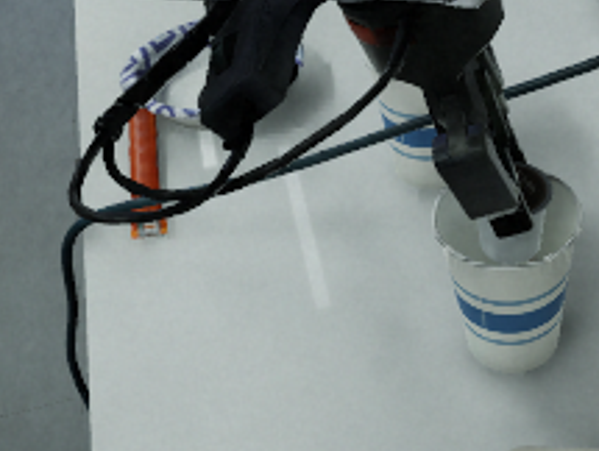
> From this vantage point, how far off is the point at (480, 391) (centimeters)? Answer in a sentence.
The depth of the point at (480, 391) is 67.5 centimetres.
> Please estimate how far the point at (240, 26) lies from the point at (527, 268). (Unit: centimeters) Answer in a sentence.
distance from the point at (240, 26) to the point at (527, 268) is roughly 21.2 centimetres
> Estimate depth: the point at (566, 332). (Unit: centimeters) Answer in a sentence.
The point at (566, 332) lies at roughly 69.7 centimetres from the camera.
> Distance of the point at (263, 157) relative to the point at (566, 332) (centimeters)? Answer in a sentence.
The distance from the point at (566, 332) to the point at (263, 157) is 29.7 centimetres.
